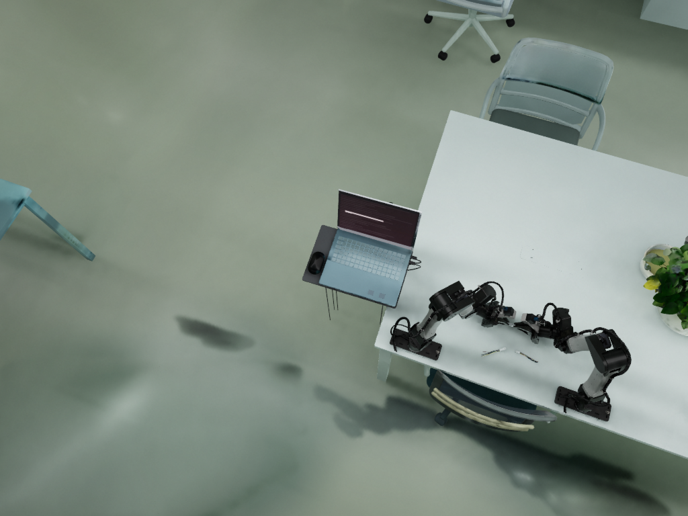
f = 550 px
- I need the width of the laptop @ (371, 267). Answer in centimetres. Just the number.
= 32
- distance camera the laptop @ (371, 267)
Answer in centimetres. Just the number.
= 216
